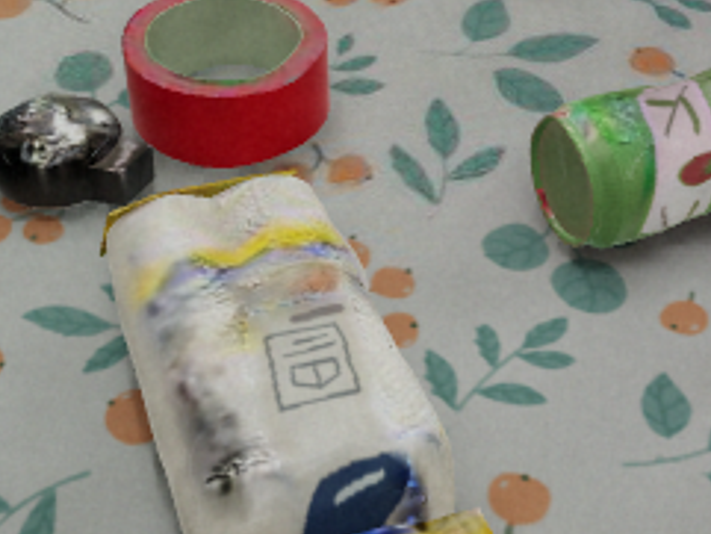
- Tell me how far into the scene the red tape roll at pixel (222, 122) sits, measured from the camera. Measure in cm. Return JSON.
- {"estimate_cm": 76.5}
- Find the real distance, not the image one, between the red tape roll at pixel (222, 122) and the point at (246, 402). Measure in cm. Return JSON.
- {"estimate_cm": 20.2}
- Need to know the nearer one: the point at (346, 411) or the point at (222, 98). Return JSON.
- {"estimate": "point at (346, 411)"}
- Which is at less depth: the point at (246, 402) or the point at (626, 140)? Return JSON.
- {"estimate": "point at (246, 402)"}
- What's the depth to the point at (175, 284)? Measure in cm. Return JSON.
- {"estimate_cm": 65.8}
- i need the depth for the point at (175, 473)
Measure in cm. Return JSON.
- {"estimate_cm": 59.6}
